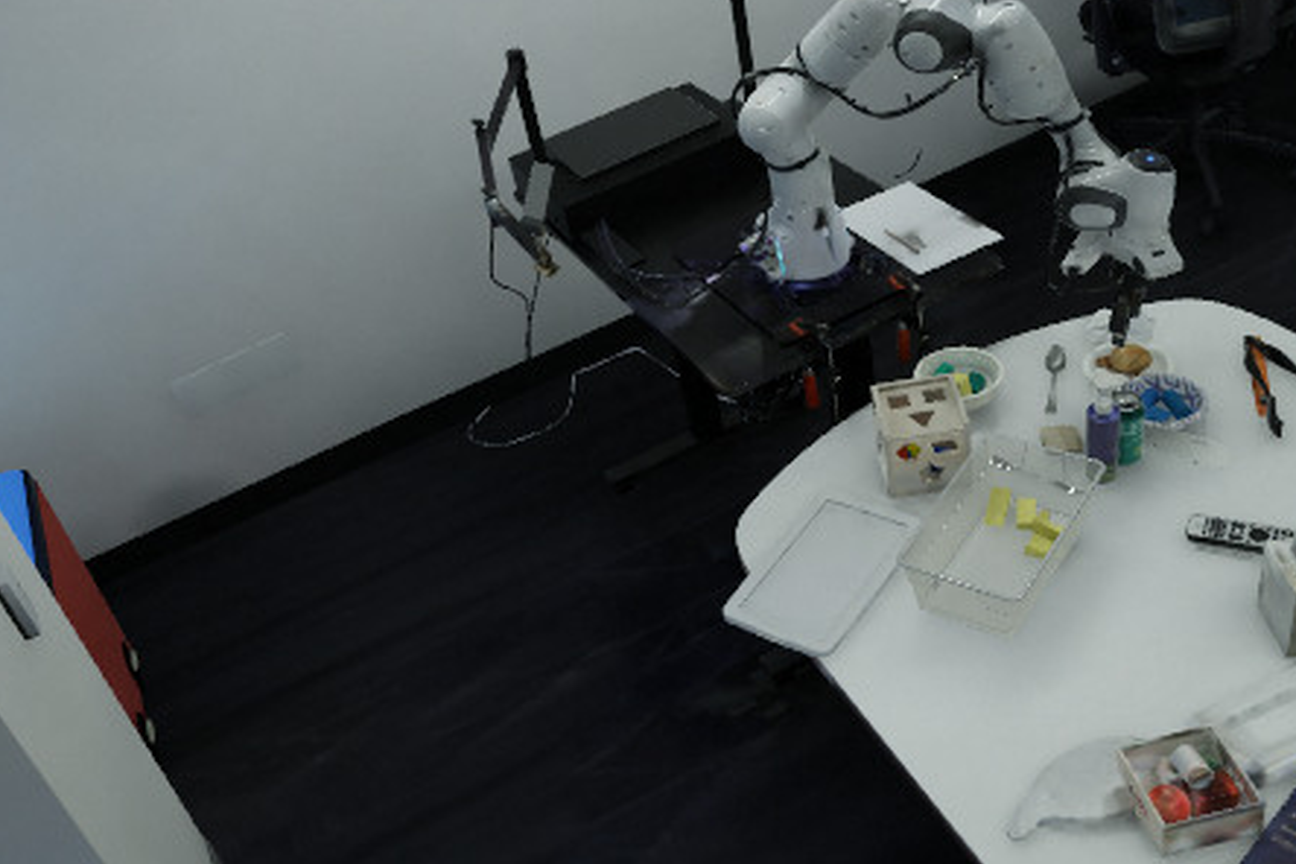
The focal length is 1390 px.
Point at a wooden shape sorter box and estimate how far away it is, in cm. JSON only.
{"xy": [938, 413], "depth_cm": 231.6}
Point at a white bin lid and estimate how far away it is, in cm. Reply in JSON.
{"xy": [830, 582], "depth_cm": 224.1}
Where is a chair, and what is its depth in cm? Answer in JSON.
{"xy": [1215, 1], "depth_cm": 374.3}
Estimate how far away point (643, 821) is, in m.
2.866
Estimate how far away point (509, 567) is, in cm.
354.9
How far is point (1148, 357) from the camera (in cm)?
246.9
